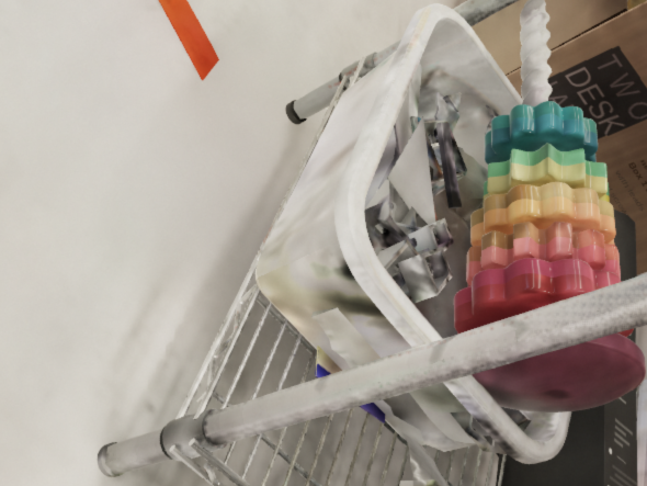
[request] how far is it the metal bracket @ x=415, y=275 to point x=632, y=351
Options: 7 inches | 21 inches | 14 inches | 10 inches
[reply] 7 inches
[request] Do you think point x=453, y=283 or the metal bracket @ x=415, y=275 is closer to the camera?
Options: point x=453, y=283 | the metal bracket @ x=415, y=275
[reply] the metal bracket @ x=415, y=275
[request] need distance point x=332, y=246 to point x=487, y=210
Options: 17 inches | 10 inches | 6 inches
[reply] 6 inches
